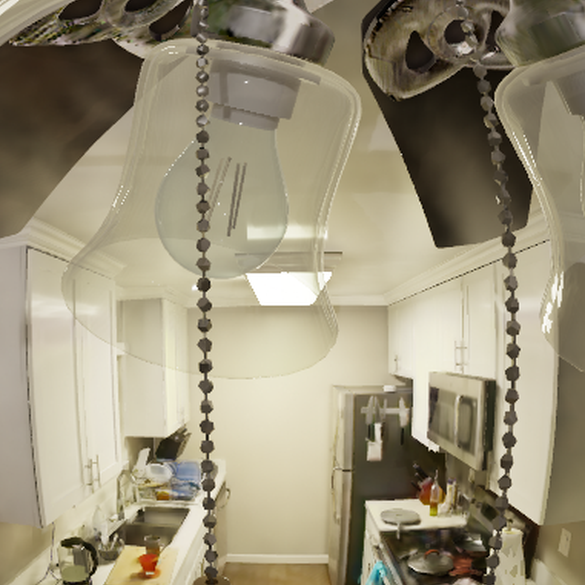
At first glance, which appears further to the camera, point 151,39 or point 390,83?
point 390,83

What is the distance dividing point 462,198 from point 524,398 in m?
1.332

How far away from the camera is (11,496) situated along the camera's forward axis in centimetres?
126.0

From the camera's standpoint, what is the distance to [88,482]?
5.416 ft

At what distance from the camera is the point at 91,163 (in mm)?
1011

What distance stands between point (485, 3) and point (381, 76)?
8.4 cm

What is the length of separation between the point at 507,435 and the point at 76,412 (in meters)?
1.860

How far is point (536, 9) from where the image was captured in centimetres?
11.7

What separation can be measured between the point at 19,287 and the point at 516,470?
6.338 ft

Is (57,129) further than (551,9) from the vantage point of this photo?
Yes

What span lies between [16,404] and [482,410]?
1.818m

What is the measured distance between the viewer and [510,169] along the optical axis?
1.451ft

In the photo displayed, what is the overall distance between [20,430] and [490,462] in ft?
6.040

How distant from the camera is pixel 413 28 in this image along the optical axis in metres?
0.228

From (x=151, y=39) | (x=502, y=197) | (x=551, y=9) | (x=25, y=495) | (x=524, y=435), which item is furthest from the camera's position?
(x=524, y=435)

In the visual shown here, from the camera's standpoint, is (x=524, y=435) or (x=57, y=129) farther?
(x=524, y=435)

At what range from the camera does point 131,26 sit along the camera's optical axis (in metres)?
0.216

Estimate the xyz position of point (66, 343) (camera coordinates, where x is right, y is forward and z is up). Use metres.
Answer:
(-0.872, 1.619, -0.172)

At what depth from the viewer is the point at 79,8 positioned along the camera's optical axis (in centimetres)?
19.4

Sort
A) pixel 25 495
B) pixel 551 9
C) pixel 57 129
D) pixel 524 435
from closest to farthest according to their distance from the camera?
pixel 551 9
pixel 57 129
pixel 25 495
pixel 524 435

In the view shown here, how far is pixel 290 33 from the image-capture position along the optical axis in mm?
134

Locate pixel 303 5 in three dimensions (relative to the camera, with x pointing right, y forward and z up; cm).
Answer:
(0.7, 14.4, 10.4)

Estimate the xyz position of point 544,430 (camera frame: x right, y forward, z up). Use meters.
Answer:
(0.889, 1.379, -0.423)
